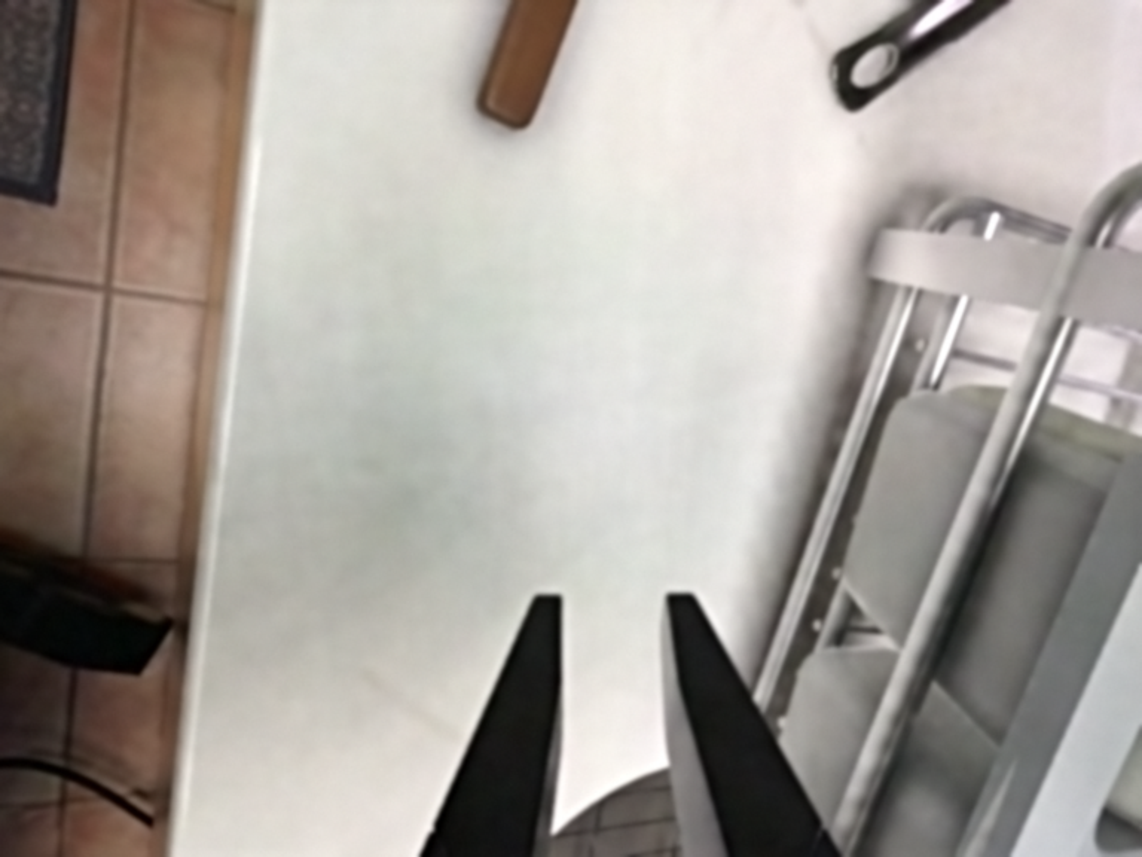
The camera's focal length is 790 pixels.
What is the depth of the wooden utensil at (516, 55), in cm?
18.0
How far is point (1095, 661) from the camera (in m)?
0.143
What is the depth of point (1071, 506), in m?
0.166
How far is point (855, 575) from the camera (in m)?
0.236
